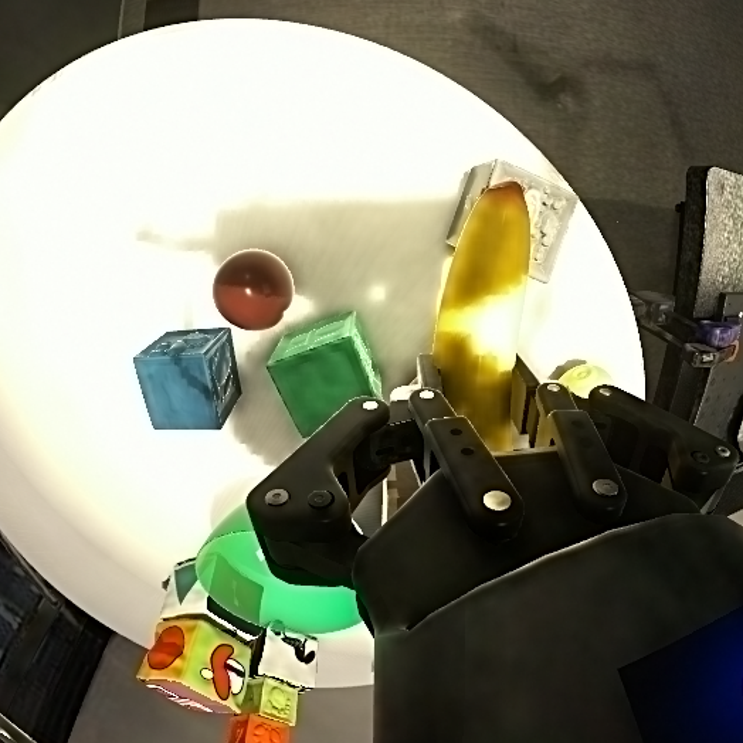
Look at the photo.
the blue block near 203,397 left or right of hand: left
tip-to-dark red fruit near 248,278 offset (cm; positive means left and up and forward): [11.3, 3.4, 4.8]
tool-frame up/down offset to the blue block near 203,397 (cm; use signs: + is up): -4.0
the blue block near 203,397 along-axis offset from the gripper tips (cm): 4.4
